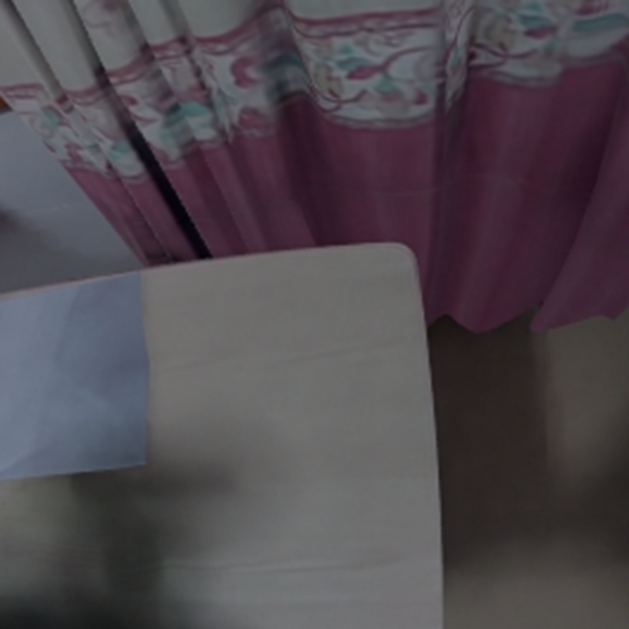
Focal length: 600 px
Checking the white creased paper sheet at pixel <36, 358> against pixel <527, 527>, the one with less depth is the white creased paper sheet at pixel <36, 358>.
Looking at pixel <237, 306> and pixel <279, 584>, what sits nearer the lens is pixel <279, 584>.
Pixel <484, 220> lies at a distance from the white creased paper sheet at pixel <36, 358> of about 65.6 centimetres.
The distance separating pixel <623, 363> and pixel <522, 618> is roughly 61.3 centimetres.
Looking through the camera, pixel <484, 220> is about 88.6 centimetres away.
